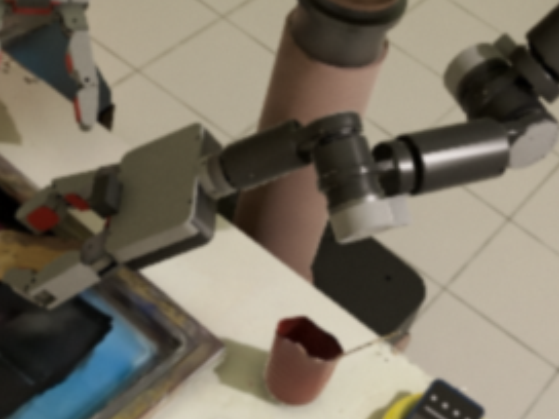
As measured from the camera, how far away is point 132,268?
1234 millimetres

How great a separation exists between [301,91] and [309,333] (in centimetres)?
45.7

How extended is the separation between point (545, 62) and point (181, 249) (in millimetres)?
439

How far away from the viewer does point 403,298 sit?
216.6cm

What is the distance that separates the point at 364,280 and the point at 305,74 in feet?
2.042

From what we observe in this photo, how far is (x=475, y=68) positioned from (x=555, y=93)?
0.093 meters

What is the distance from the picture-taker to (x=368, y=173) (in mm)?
1129

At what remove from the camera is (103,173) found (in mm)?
1310

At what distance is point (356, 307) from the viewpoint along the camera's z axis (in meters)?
2.131

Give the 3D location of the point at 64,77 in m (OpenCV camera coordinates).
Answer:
(-0.363, -0.225, 1.985)

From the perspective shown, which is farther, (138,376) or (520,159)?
(138,376)

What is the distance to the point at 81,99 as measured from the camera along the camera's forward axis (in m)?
1.453

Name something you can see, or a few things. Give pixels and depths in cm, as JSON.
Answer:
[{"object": "dark red cup", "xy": [301, 358], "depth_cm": 131.0}]

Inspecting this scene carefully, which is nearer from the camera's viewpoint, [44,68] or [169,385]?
[169,385]

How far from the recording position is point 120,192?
1.262 metres

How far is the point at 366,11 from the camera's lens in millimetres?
1575

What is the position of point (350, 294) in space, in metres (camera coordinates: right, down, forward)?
(0.132, 0.159, 2.147)

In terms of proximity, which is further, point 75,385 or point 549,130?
point 75,385
